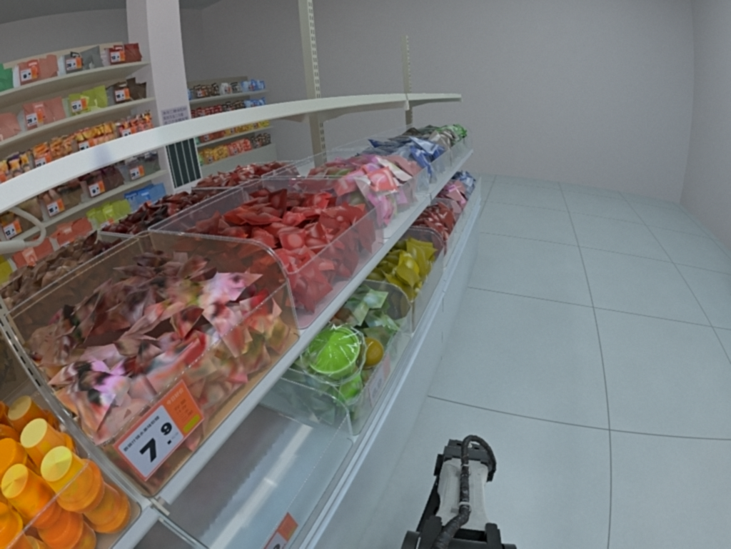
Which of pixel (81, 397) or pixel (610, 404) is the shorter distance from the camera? pixel (81, 397)
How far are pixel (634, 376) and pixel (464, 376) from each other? 0.759 m
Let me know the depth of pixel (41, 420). 0.222 m
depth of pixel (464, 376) 1.276 m
